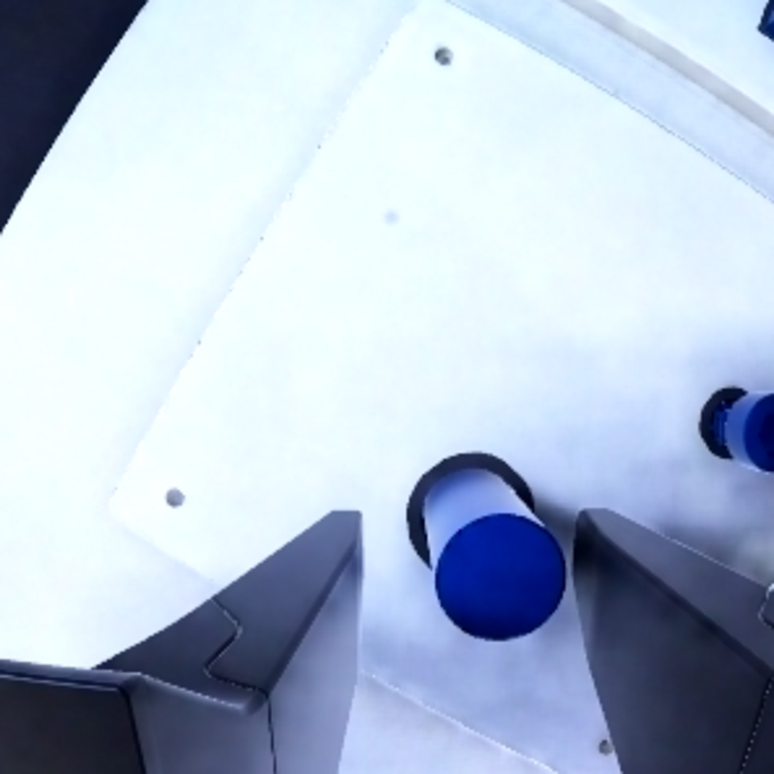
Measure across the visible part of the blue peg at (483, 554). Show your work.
True size ≈ 1.5 cm
Edge pixels: (432, 563), (557, 542)
Size in pixels = √((557 - 432)² + (563 - 542)²) = 127 px
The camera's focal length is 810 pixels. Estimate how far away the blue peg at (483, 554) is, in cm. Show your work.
Depth = focal length · true size / size in pixels = 810 · 1.5 / 127 = 9.6 cm
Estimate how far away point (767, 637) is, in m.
0.061
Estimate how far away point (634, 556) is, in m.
0.084
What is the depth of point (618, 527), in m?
0.094
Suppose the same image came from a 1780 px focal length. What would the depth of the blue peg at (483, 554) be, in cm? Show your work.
Depth = focal length · true size / size in pixels = 1780 · 1.5 / 127 = 21.0 cm
